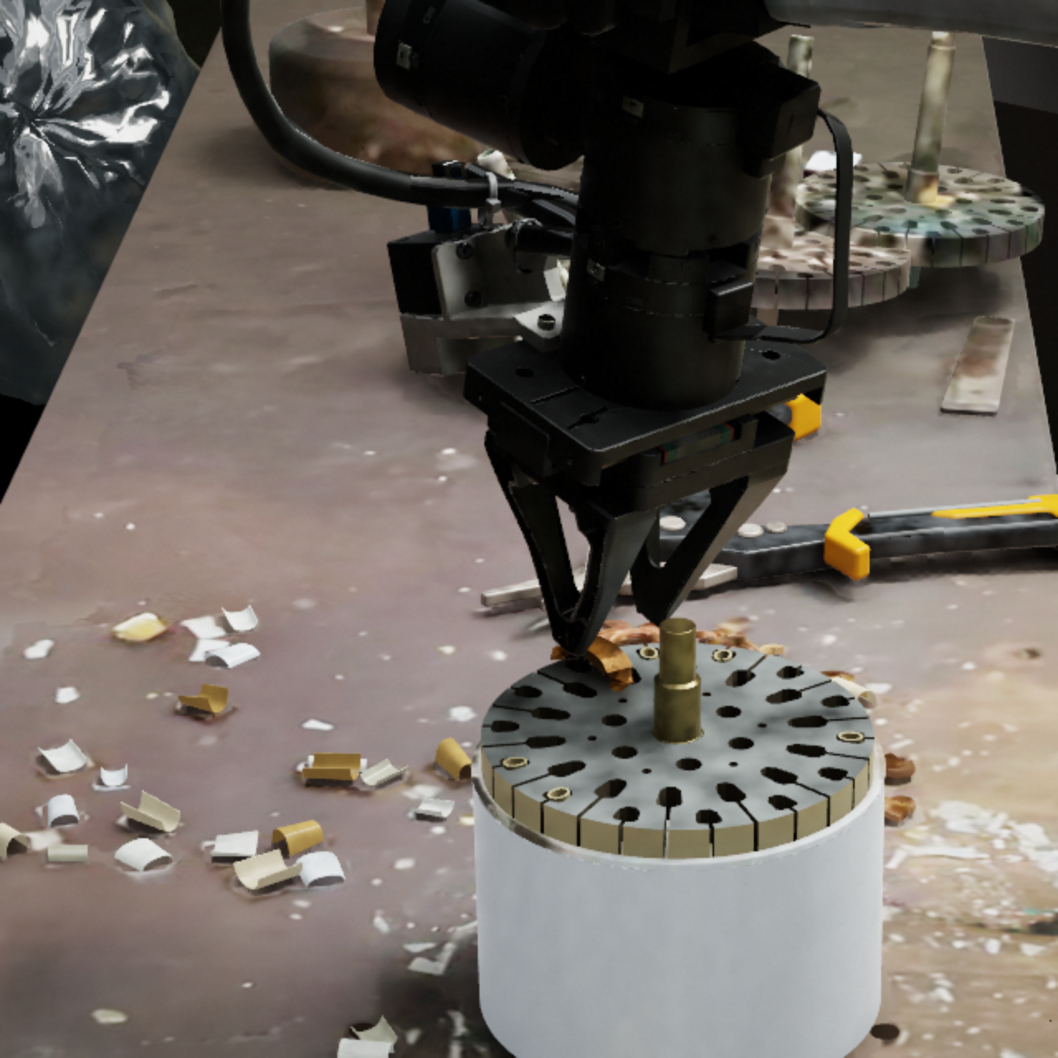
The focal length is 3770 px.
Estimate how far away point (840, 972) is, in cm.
118.5
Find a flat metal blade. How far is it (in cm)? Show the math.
Pixel: (964, 394)
Edge pixels: (957, 362), (1006, 371)
Size in pixels = √((1006 − 957)² + (371 − 362)²) = 50 px
True size ≈ 2.4 cm
Depth = focal length × true size ÷ size in pixels = 3770 × 2.4 ÷ 50 = 181.0 cm
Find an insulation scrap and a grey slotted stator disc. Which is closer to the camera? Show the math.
Insulation scrap: at (349, 772), depth ≈ 137.4 cm
Grey slotted stator disc: at (556, 761), depth ≈ 118.2 cm
Compare the depths: 118.2 < 137.4
Answer: grey slotted stator disc
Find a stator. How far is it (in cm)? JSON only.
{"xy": [948, 209], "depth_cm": 179.6}
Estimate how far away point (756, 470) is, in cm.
118.2
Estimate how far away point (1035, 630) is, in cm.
148.2
